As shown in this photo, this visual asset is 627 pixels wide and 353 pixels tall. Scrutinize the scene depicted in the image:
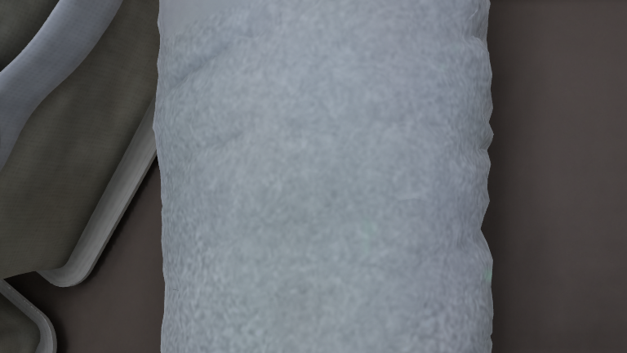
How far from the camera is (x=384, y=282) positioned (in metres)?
0.13

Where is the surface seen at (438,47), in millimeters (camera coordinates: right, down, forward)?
(26, -26, 139)

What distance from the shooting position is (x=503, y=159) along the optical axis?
0.649ft

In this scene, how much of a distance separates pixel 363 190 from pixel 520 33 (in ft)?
0.32

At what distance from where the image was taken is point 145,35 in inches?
9.00

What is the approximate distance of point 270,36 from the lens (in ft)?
0.46

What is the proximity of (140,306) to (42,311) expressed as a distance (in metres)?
0.05

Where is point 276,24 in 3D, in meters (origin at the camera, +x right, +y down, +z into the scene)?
(-0.008, -0.031, 0.139)

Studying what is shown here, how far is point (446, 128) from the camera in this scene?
13.7 cm

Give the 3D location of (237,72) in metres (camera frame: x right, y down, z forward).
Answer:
(-0.016, -0.022, 0.141)

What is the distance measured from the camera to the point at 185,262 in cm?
14.7

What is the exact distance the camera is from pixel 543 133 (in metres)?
0.19

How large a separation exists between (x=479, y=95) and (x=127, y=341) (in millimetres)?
162

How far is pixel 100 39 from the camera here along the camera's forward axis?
0.21 m

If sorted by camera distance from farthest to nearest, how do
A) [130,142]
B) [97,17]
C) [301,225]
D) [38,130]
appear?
[130,142], [38,130], [97,17], [301,225]

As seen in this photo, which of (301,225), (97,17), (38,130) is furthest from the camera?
(38,130)

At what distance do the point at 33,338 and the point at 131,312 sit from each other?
41 millimetres

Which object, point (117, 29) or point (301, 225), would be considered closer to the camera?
point (301, 225)

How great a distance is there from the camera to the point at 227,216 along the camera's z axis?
0.456ft

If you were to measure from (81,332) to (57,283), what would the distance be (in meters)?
0.02

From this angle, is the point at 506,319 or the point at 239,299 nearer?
the point at 239,299

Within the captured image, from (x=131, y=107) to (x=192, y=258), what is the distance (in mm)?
113

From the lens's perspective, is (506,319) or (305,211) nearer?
(305,211)
